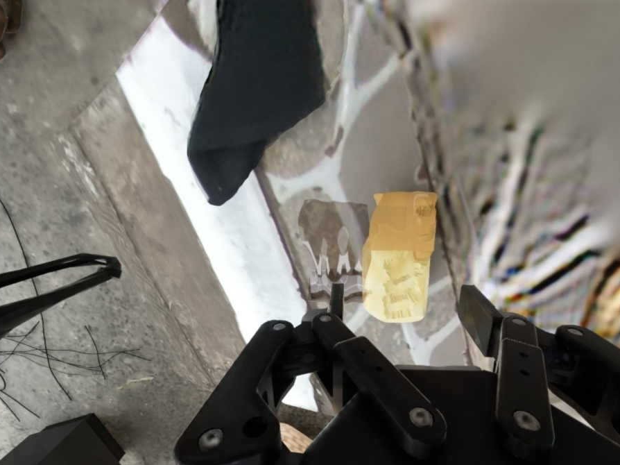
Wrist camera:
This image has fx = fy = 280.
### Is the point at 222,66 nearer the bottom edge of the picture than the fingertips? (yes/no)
No.

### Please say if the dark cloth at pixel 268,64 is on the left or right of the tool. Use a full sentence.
Measured against the claw, the dark cloth at pixel 268,64 lies left.

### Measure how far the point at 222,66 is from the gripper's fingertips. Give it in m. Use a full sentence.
The gap between the jaw tips and the point at 222,66 is about 0.177 m.

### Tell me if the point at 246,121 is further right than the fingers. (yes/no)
no

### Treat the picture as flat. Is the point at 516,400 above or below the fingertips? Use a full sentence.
The point at 516,400 appears below the fingertips in the picture.

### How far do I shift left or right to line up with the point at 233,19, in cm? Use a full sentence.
The left/right displacement of the point at 233,19 relative to the tool tip is 9.8 cm to the left.

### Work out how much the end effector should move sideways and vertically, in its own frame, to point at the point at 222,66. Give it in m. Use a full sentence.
Move the gripper 0.110 m to the left and 0.133 m up.

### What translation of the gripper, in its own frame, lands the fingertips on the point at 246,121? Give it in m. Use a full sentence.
Move 0.099 m to the left, 0.102 m up and 0.045 m forward.

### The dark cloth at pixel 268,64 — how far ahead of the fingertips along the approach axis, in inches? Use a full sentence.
The forward offset of the dark cloth at pixel 268,64 from the gripper's fingertips along the gripper's axis is 1.5 in.

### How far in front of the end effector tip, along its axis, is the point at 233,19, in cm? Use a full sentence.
In the gripper's forward direction, the gap from the tips to the point at 233,19 measures 3.8 cm.

